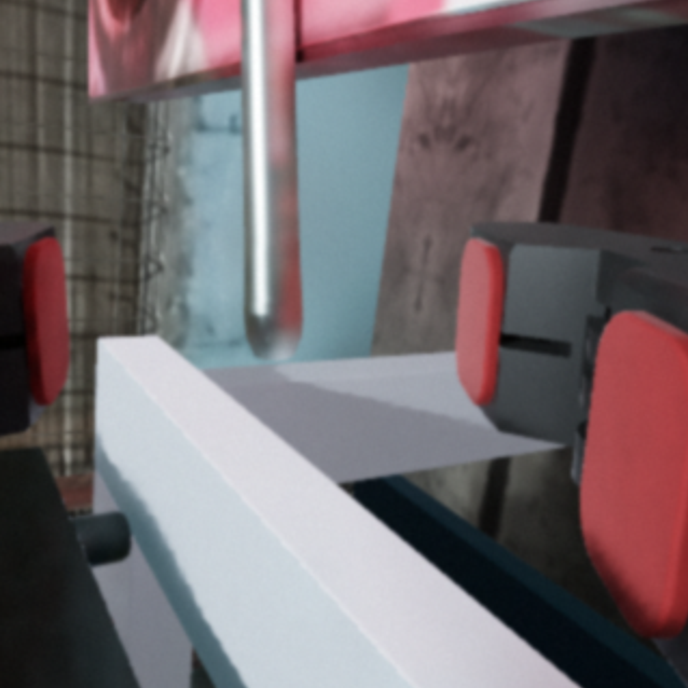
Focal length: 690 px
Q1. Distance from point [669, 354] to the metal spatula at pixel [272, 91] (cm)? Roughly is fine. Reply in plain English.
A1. distance from the metal spatula at pixel [272, 91] to point [669, 354] is roughly 11 centimeters

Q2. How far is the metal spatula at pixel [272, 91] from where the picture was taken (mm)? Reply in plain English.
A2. The camera sees the metal spatula at pixel [272, 91] at a depth of 156 millimeters.

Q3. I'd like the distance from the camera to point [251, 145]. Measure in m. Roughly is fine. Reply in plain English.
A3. The camera is separated from point [251, 145] by 0.16 meters.

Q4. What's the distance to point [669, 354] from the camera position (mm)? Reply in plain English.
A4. Relative to the camera, point [669, 354] sits at a depth of 75 millimeters.

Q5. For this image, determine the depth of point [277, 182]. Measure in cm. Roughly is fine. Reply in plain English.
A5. Point [277, 182] lies at roughly 16 centimeters from the camera.

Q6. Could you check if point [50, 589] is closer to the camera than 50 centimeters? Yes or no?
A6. Yes

